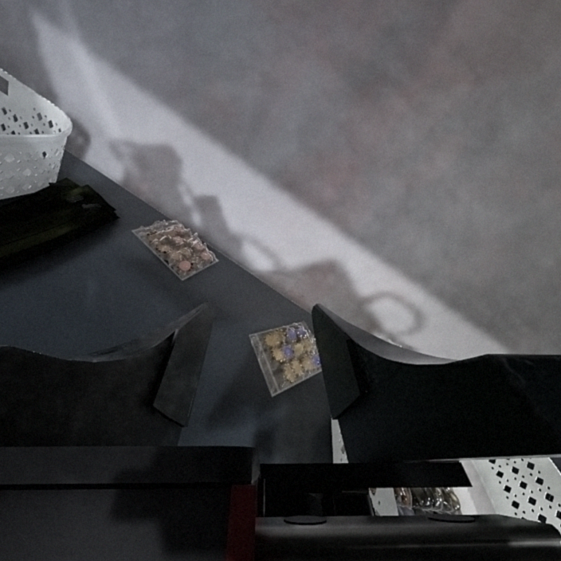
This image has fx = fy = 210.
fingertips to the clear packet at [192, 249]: 14cm.
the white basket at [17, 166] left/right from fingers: 20cm to the left.
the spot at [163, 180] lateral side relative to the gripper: Left.
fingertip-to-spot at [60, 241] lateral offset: 18cm to the left.
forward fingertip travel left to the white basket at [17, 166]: 10cm.
